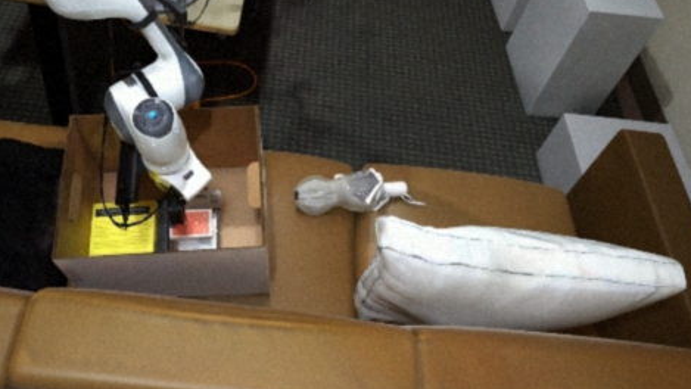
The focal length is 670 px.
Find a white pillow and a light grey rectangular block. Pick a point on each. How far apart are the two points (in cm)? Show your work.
White pillow: pixel (413, 258), depth ≈ 116.1 cm
Light grey rectangular block: pixel (566, 15), depth ≈ 230.5 cm
Offset in the image plane ≈ 98.4 cm
Depth offset = 230.5 - 116.1 = 114.4 cm
Distance = √(offset in the image plane² + depth offset²) = √(98.4² + 114.4²) = 150.9 cm
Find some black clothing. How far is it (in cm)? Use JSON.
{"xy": [8, 170], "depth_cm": 143.4}
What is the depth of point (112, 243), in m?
1.45
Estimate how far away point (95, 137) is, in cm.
144.0
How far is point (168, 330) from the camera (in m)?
0.97
